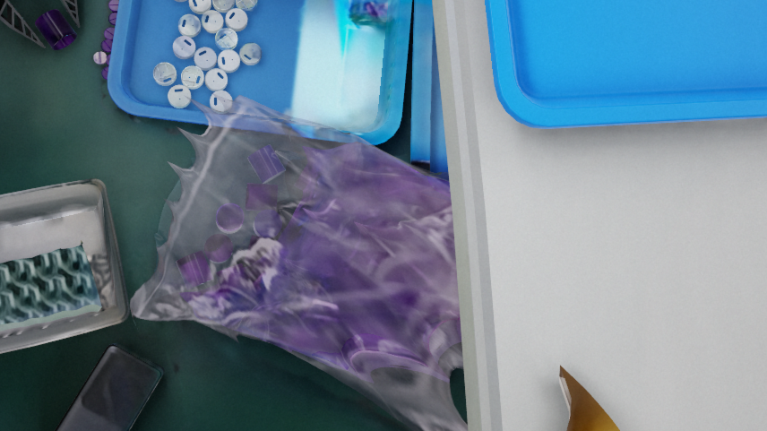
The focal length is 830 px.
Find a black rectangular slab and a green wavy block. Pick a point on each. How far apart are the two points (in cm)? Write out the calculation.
Black rectangular slab: pixel (92, 419), depth ≈ 73.8 cm
Green wavy block: pixel (8, 288), depth ≈ 77.1 cm
Difference in the image plane ≈ 14.3 cm
Depth difference = 77.1 − 73.8 = 3.3 cm
Straight-line distance = √(difference in the image plane² + depth difference²) = √(14.3² + 3.3²) = 14.7 cm
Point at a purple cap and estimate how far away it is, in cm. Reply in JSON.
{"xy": [57, 39], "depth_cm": 81.3}
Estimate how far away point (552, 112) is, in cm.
41.6
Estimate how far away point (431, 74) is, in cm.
87.1
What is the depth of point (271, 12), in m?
0.883
